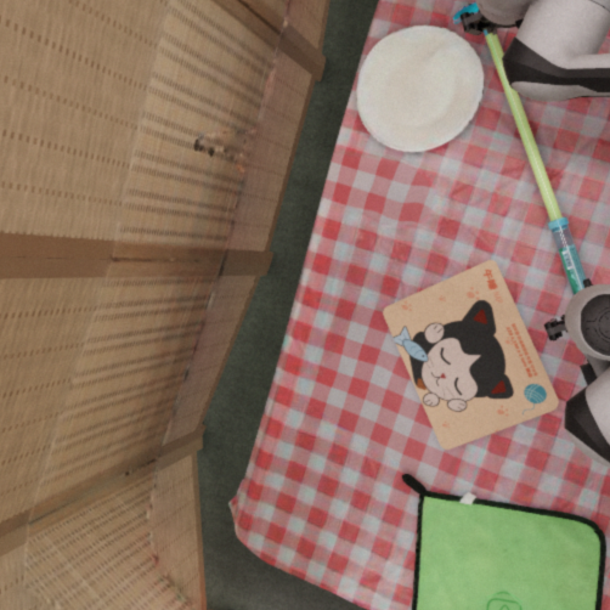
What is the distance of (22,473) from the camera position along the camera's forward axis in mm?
1368

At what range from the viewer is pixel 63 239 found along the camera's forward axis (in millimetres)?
1192

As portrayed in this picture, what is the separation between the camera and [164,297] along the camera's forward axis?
163.8 centimetres

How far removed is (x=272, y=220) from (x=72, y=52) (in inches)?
42.54

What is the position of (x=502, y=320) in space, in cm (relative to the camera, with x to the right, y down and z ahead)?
(31.8, 2.5, 137.7)

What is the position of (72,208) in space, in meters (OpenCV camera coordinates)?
(-0.341, -0.141, 1.197)

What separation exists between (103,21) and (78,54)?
0.074 metres

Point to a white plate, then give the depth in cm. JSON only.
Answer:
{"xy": [440, 97], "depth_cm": 139.1}

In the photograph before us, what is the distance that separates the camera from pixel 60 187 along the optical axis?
1.153 m

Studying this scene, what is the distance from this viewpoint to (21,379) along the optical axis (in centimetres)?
123.6

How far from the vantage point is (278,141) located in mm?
2019

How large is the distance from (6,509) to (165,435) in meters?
0.658

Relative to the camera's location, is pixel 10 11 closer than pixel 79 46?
Yes

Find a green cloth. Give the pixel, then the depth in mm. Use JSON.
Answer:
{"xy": [489, 594], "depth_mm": 1394}

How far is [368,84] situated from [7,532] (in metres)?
0.984

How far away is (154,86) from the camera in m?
1.350

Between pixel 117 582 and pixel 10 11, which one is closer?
pixel 10 11

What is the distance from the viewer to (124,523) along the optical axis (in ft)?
6.010

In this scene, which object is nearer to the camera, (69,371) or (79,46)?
(79,46)
